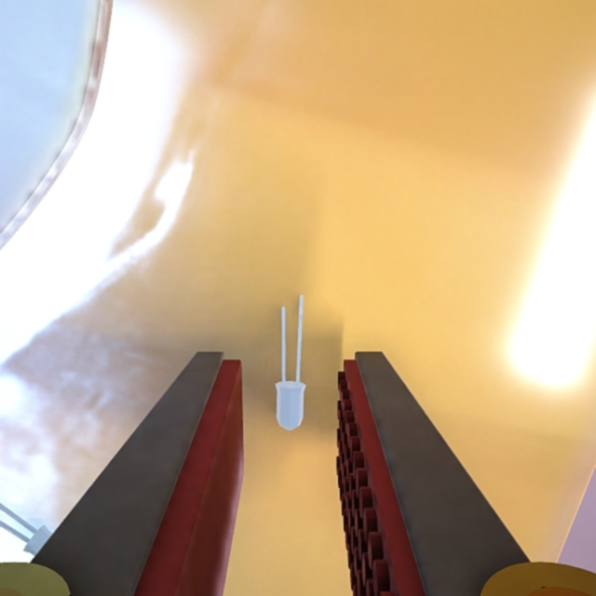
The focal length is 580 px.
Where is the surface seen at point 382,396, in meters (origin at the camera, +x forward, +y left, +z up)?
(0.079, -0.011, -0.013)

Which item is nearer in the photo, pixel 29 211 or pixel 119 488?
pixel 119 488

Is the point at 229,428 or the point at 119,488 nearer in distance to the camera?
the point at 119,488

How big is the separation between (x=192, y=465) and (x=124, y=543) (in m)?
0.015

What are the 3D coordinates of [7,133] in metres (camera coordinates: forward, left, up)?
(0.083, 0.041, 0.023)

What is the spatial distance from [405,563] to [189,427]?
32mm

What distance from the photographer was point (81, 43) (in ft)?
0.251

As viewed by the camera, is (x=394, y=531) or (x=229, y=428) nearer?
(x=394, y=531)

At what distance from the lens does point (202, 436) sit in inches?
2.73

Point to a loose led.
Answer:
[291,408]

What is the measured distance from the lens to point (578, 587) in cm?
3.7

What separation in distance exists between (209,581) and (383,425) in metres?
0.026

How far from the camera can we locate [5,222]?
7.8 cm

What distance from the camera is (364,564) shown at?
0.058 metres

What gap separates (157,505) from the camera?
0.054 m

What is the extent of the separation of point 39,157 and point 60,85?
0.011 meters

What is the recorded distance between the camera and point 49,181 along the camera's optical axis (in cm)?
8.0

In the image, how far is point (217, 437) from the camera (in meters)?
0.069
